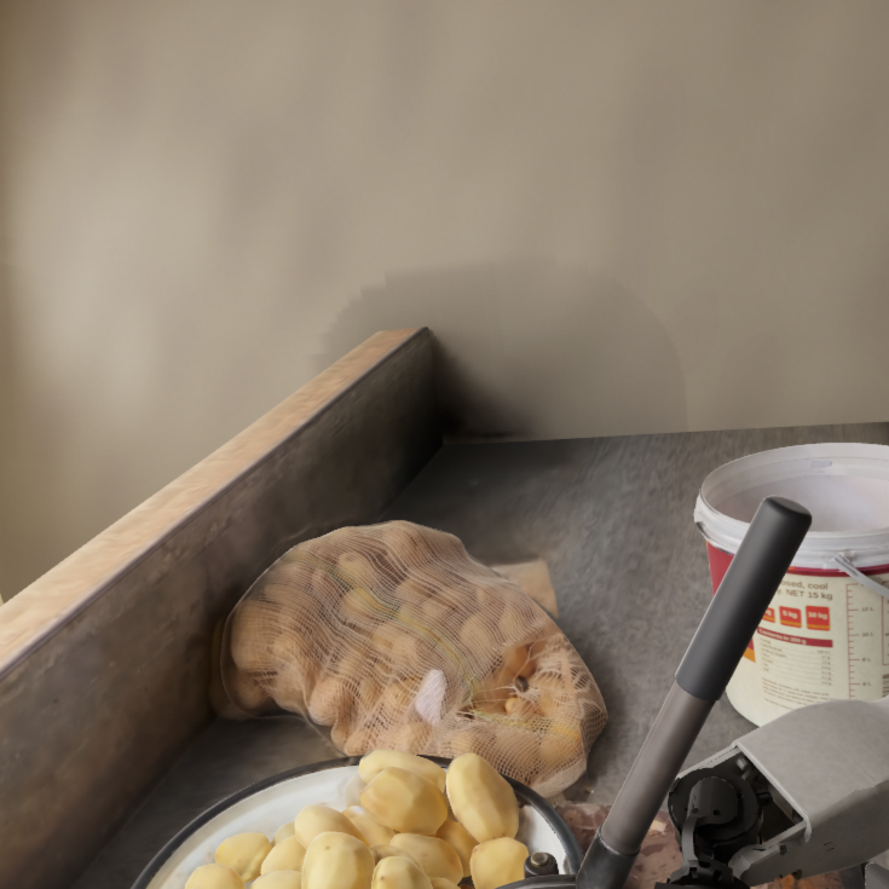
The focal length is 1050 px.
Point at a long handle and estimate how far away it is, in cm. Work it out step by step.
Pixel: (690, 687)
Edge pixels: (681, 663), (726, 686)
Apparent size = √((726 - 681)² + (686 - 663)²) = 51 px
True size ≈ 2.4 cm
Distance from the camera = focal length × true size / apparent size = 1050 × 2.4 / 51 = 49.4 cm
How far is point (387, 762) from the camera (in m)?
1.179
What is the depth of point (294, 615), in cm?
150.8
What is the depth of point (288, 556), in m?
1.637
